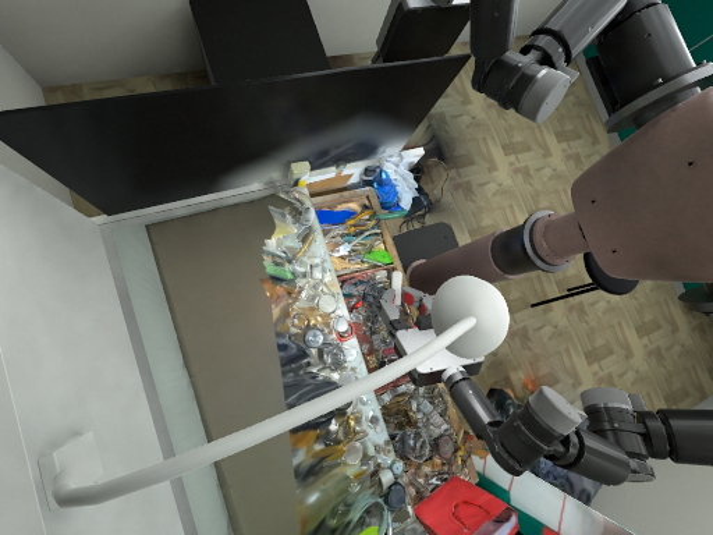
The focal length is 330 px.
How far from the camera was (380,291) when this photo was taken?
0.87m

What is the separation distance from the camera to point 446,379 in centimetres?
59.4

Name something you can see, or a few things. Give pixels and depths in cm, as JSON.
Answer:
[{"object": "blue plastic bag", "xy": [383, 187], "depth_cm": 92.5}]

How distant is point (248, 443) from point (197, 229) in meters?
0.56

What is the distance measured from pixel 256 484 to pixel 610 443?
620 millimetres

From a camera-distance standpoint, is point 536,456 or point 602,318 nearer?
point 536,456

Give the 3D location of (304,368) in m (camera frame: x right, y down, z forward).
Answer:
(-0.111, 0.215, 0.710)

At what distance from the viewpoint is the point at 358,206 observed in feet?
2.99

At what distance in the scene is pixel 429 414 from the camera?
84.3cm

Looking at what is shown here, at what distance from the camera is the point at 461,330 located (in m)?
0.39

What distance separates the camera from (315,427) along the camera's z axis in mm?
688

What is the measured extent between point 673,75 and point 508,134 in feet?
5.97

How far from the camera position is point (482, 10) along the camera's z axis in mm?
459

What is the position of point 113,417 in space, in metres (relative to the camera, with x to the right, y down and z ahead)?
(-0.367, 0.226, 0.505)

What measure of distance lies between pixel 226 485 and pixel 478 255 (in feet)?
2.86

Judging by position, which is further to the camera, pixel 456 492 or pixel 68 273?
pixel 456 492

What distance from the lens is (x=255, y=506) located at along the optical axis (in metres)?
0.64

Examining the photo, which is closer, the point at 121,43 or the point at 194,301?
the point at 194,301
